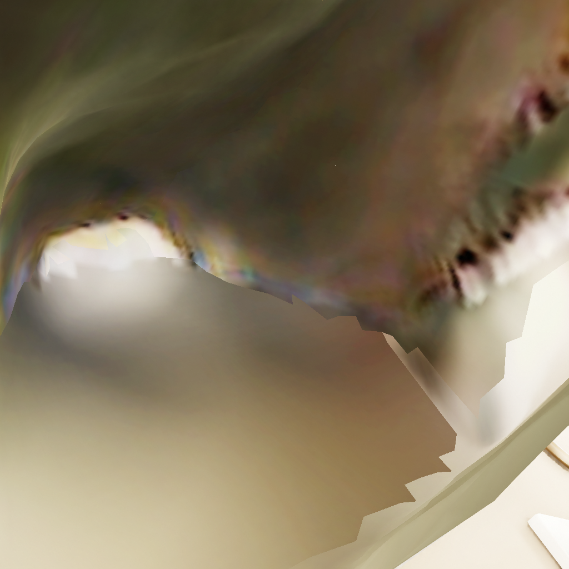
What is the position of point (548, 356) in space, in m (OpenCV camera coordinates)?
(0.059, 0.016, 0.108)

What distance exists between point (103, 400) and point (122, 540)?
31 millimetres

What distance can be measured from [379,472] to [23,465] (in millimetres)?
73

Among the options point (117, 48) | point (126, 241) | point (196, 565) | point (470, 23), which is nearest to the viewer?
point (117, 48)

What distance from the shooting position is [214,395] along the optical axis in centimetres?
11.5

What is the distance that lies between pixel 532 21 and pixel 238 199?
0.267 feet

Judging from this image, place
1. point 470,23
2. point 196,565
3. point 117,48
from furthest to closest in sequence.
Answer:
1. point 470,23
2. point 196,565
3. point 117,48

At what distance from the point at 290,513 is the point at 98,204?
8.5 centimetres

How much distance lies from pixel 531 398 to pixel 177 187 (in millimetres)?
104

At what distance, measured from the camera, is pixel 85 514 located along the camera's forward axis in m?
0.083

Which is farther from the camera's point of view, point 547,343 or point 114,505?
point 547,343

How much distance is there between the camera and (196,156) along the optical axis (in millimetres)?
126

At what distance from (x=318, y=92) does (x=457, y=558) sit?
0.358ft

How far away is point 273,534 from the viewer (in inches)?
3.53

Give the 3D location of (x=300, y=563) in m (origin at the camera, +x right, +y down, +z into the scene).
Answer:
(0.003, 0.050, 0.086)

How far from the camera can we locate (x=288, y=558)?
8.6cm

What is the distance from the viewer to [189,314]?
0.445 feet

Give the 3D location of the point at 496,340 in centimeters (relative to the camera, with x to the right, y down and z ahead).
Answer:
(5.3, 1.4, 12.1)

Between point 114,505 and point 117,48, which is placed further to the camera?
point 114,505

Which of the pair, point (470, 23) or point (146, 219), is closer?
point (470, 23)

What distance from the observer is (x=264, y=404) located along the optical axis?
0.117m

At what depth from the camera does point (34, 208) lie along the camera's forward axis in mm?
101

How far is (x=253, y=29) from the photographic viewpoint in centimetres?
7.7
